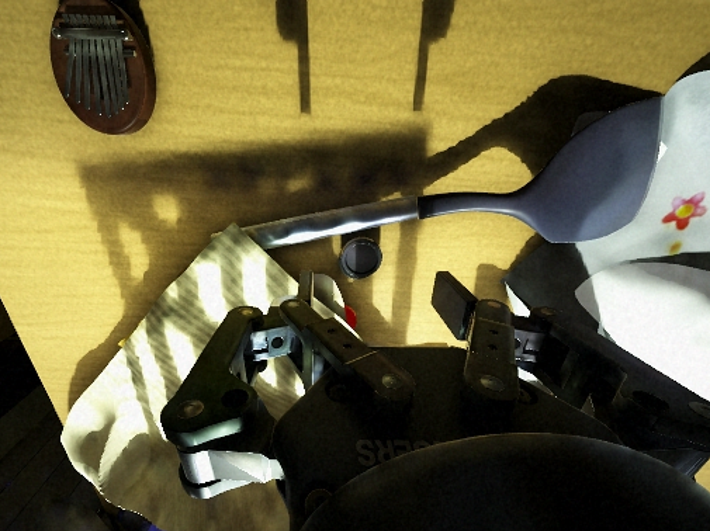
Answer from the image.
I need the width of the short black cylinder @ (x=359, y=253).
=> approx. 0.032 m
Report the point-to-point distance between the short black cylinder @ (x=359, y=253) and the utensil @ (x=622, y=160).
=> approx. 0.184 m
Looking at this photo, what's the depth of the short black cylinder @ (x=359, y=253)?
=> approx. 0.224 m
From this vantage point, how far off is the utensil?
=> approx. 0.192 m
